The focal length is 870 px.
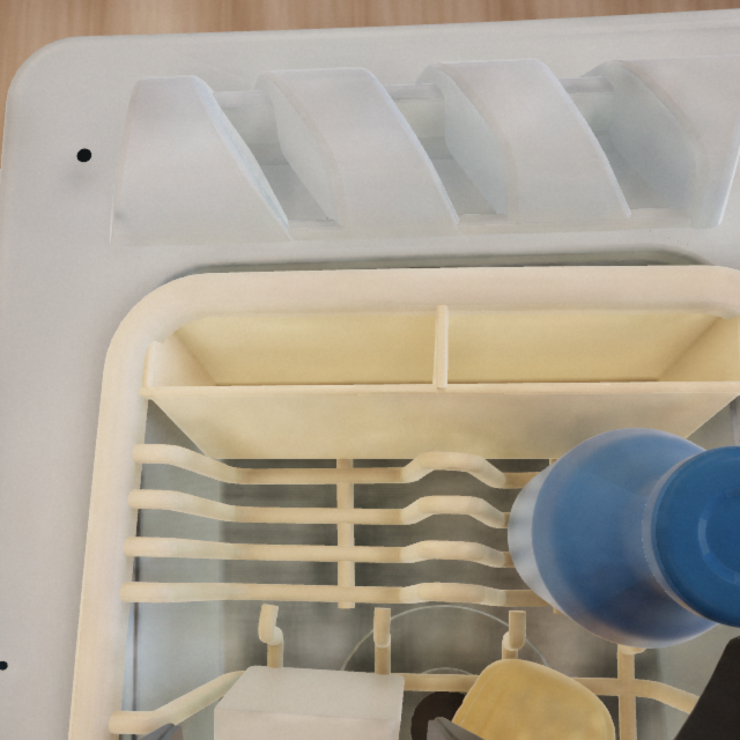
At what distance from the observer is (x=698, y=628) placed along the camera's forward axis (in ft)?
0.375

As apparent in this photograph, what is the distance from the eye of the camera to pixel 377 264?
171mm

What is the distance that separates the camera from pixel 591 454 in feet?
0.400

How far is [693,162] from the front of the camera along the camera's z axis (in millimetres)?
154

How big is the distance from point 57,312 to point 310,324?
0.162 feet

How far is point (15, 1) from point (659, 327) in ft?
0.742

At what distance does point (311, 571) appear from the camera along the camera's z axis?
20.9 cm

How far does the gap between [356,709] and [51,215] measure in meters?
0.114

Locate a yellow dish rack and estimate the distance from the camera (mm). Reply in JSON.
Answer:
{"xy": [557, 330], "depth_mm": 170}

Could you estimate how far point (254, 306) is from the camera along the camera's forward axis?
161 millimetres

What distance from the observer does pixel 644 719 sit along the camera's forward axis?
19.9 centimetres

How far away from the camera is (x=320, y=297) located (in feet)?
0.523

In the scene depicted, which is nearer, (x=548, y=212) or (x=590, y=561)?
(x=590, y=561)

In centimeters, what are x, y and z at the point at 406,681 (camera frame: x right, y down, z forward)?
(0.8, 7.0, 19.7)

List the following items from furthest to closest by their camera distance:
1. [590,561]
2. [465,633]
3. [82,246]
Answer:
[465,633], [82,246], [590,561]

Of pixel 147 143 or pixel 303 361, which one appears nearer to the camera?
pixel 147 143

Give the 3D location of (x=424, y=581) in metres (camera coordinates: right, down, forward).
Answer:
(0.013, 0.050, 0.208)

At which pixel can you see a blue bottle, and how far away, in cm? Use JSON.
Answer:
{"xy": [639, 569], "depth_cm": 10.3}

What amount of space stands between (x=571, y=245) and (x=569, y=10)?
13.2cm
